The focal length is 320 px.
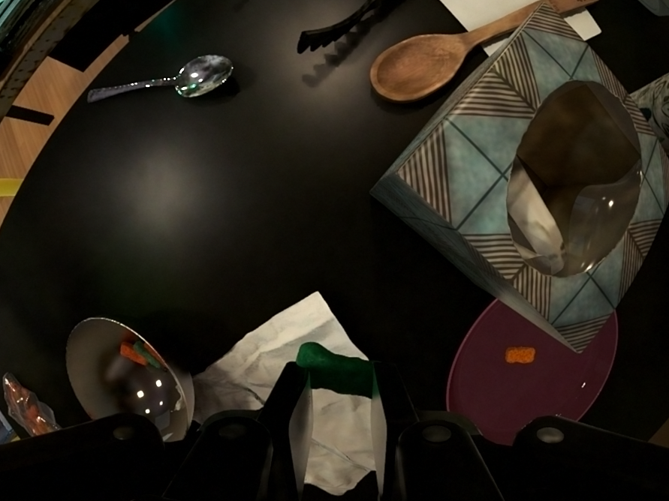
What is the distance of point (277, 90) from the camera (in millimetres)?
223

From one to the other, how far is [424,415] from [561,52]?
0.139 m

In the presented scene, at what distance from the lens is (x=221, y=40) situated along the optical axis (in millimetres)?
218

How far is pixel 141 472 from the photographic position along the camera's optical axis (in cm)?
3.5

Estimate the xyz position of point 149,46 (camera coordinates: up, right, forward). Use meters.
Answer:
(0.185, -0.167, 0.218)

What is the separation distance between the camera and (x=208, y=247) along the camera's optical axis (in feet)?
0.784

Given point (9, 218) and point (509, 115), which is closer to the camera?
point (509, 115)

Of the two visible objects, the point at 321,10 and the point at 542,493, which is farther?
the point at 321,10

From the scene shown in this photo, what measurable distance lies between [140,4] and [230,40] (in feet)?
0.585

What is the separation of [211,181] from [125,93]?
5.02 inches

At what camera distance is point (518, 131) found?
95 millimetres

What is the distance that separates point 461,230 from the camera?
0.103 metres

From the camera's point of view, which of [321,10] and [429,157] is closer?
[429,157]

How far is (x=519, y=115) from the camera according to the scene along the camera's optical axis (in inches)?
3.70

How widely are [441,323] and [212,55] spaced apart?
0.908 feet

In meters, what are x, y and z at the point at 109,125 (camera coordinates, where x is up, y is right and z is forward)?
(0.114, -0.202, 0.228)

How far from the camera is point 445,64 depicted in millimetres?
206
